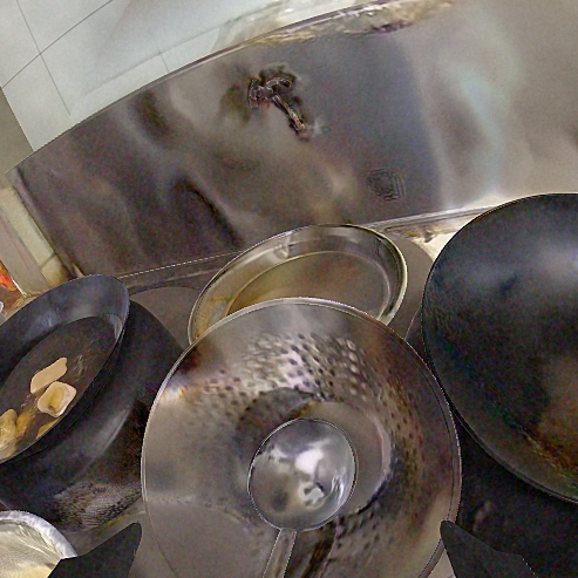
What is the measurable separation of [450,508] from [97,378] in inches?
14.81

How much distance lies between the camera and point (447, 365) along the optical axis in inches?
11.11

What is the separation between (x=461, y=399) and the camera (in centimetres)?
25.6

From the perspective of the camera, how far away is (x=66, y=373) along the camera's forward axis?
1.616 feet

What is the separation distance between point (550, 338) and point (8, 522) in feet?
1.865

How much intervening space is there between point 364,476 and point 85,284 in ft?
1.808

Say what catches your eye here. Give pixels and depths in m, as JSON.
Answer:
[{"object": "pale yellow slab", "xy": [8, 419], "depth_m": 0.437}, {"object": "steel ladle", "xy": [308, 473], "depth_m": 0.376}, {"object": "cream slab", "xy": [51, 376], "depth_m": 0.489}, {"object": "black wok", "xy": [67, 317], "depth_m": 0.620}]

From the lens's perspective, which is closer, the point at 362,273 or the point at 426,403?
the point at 426,403

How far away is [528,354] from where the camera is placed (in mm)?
323

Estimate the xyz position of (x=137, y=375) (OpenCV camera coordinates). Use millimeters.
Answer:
(-193, 111, 457)

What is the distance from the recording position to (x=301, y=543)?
1.060 feet

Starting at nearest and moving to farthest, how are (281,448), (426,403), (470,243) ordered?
1. (426,403)
2. (470,243)
3. (281,448)

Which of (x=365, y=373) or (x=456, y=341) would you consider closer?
(x=456, y=341)

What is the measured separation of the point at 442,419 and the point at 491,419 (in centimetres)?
5.1

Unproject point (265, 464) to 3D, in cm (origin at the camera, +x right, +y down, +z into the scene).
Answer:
(-2.5, 18.8, 38.0)

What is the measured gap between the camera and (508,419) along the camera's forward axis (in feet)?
0.853

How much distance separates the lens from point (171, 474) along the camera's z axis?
1.153 ft

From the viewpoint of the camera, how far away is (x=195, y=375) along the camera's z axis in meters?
0.376
